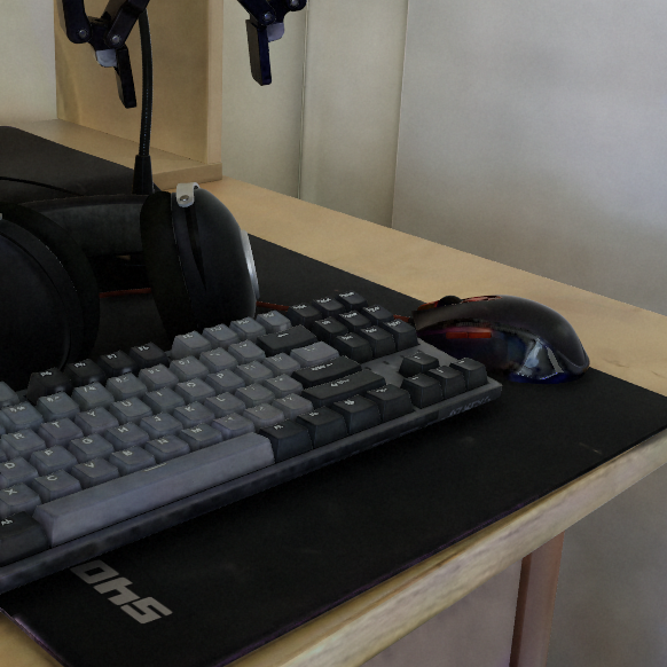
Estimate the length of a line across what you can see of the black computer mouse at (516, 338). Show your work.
Real span ~ 11.6 cm
Edge pixels: (429, 302), (587, 367)
Span in pixels = sqrt((587 - 429)**2 + (367 - 302)**2) = 171 px
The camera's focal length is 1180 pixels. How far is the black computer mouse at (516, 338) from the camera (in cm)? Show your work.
Distance = focal length * real span / span in pixels = 1180 * 11.6 / 171 = 80.0 cm
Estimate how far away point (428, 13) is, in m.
1.378
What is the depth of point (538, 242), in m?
1.346
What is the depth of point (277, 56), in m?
1.561
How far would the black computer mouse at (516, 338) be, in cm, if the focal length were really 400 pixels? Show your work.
Distance = focal length * real span / span in pixels = 400 * 11.6 / 171 = 27.1 cm
